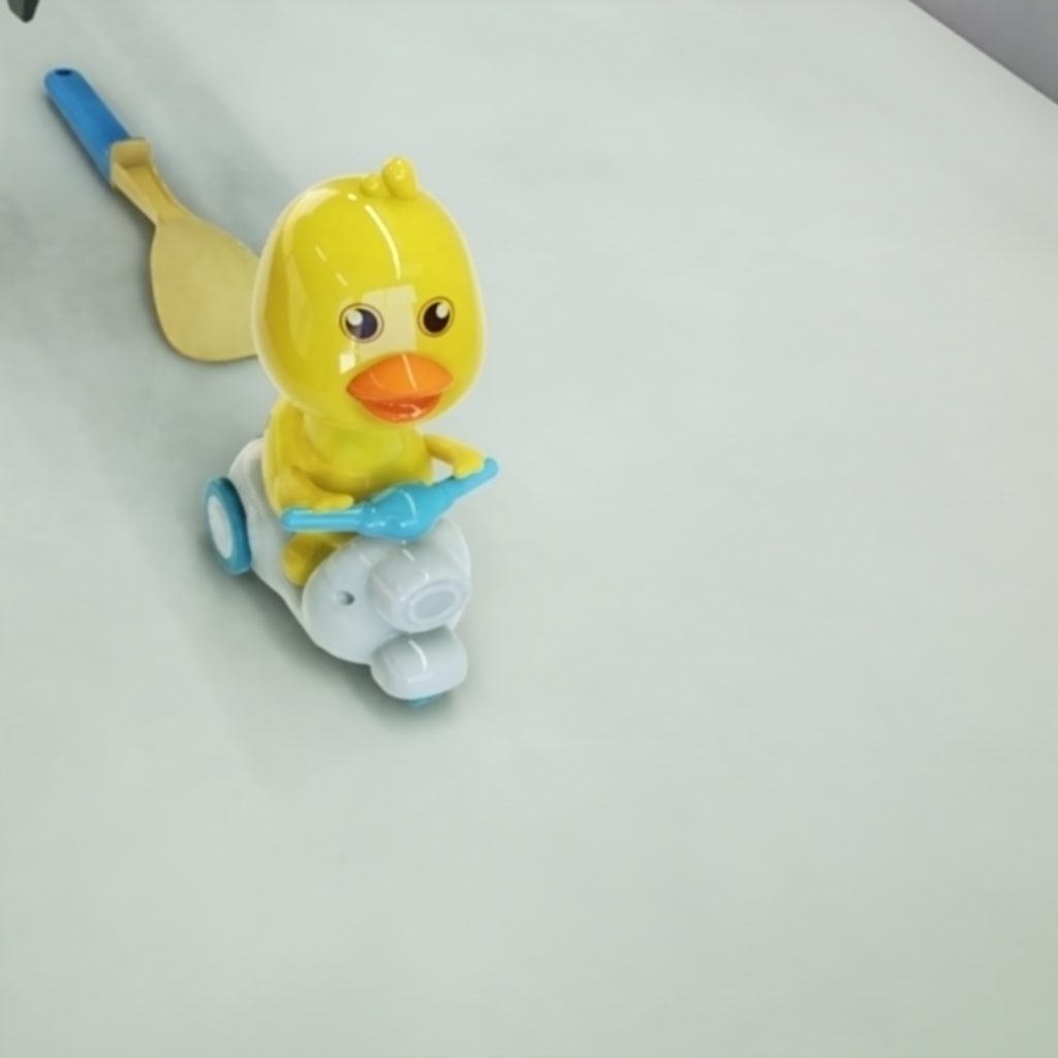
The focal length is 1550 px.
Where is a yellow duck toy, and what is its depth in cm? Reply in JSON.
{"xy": [389, 363], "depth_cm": 32.7}
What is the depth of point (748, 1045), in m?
0.326
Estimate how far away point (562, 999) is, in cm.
32.7
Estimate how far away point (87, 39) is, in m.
0.606
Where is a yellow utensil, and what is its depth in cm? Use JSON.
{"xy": [192, 267], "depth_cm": 47.9}
